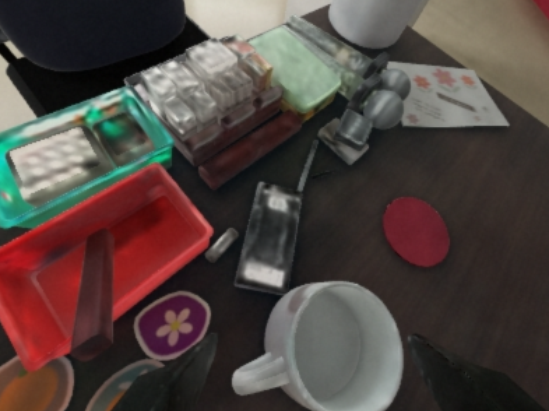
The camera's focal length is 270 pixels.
In its own frame, the gripper should go toward the long dark red block by 52 millimeters to the left and 116 millimeters up.
From the current fingertip position, the sticker at <27, 407> is reached by moving 208 millimeters to the left, 105 millimeters down and 97 millimeters forward.
The lateral correction needed for the silver-gray flat case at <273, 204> is to the left.
Projected onto the approach axis, the distance from the fingertips to the silver-gray flat case comes to 189 millimeters.
In the left-right direction, the white mug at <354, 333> is displaced from the claw by 53 millimeters to the right.
The gripper's vertical error to the reddish-brown tray at <247, 118>, expressed in its own frame, is 146 millimeters up.
Measured from the fingertips in the gripper frame, the point at <158, 357> lies 123 millimeters to the left, 86 millimeters down and 126 millimeters forward.
The horizontal offset in the image from the tool tip to the reddish-brown tray at <247, 118> is 63 millimeters to the left.
